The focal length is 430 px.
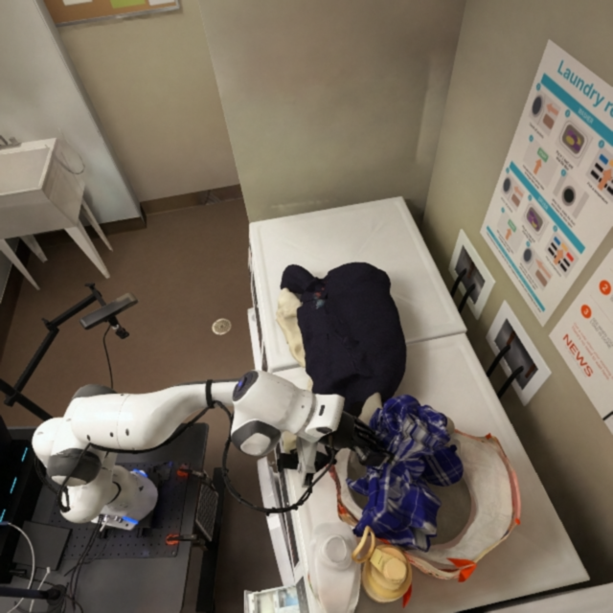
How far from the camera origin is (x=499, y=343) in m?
1.515

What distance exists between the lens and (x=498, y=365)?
156.0cm

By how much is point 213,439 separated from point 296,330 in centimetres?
131.4

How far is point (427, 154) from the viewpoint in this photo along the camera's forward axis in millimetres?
1694

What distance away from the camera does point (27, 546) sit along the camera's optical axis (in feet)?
4.646

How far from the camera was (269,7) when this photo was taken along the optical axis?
1.255 meters

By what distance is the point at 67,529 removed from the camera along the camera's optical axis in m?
1.437

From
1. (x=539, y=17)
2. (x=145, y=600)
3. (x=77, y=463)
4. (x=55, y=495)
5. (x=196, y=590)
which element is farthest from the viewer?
(x=196, y=590)

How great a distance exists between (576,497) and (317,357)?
2.836 feet

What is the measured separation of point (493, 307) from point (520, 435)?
0.453 m

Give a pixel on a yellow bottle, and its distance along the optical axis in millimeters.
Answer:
(378, 593), 833 millimeters

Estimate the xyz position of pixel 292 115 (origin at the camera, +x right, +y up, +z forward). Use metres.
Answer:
(-0.049, 0.671, 1.524)

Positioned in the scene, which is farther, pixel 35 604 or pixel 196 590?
pixel 196 590

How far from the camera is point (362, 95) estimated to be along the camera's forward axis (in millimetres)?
1485

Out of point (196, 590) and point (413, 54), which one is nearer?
point (413, 54)

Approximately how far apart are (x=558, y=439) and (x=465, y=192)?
851mm

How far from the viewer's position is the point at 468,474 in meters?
1.009

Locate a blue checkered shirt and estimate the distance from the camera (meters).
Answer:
(390, 507), 0.863 meters

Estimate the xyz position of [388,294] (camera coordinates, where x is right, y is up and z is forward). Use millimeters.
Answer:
(252, 37, 1334)

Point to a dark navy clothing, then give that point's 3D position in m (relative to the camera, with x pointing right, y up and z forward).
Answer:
(366, 351), at (0.162, -0.123, 1.176)
